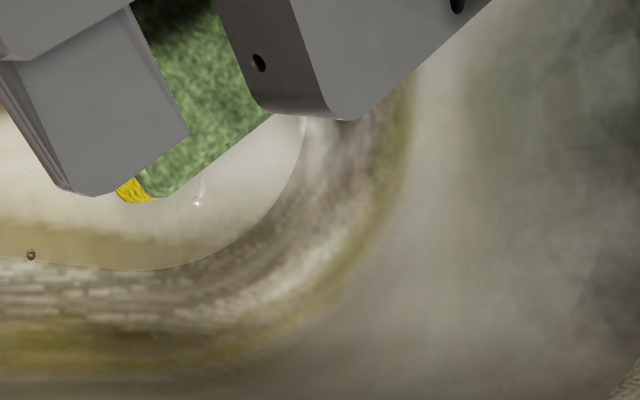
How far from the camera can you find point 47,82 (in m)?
0.080

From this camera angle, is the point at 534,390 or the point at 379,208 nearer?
the point at 534,390

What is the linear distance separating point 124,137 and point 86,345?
8.9 centimetres

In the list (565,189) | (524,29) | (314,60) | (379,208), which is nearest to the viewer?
(314,60)

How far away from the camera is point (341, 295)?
0.633 feet

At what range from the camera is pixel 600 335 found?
0.395ft

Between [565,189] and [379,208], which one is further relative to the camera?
[379,208]

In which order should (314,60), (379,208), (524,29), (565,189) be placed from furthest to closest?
(379,208) → (524,29) → (565,189) → (314,60)

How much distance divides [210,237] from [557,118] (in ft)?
0.339

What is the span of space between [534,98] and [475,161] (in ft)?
0.080

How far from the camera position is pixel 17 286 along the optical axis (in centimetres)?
15.7

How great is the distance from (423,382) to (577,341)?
0.030m

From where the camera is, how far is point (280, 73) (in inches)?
3.03

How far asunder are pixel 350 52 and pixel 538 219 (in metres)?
0.099

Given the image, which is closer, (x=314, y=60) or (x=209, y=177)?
(x=314, y=60)

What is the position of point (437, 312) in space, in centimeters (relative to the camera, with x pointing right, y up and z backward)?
(2.8, -2.7, -15.5)

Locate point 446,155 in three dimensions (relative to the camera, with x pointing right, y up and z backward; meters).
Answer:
(0.039, 0.014, -0.200)

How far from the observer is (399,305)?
6.64 inches

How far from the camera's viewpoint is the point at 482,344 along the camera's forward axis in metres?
0.134

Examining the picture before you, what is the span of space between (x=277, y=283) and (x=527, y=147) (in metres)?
0.084

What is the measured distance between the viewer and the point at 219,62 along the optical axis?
17.3cm

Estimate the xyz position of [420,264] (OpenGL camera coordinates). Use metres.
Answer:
(0.028, -0.018, -0.180)

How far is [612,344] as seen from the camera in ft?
0.383
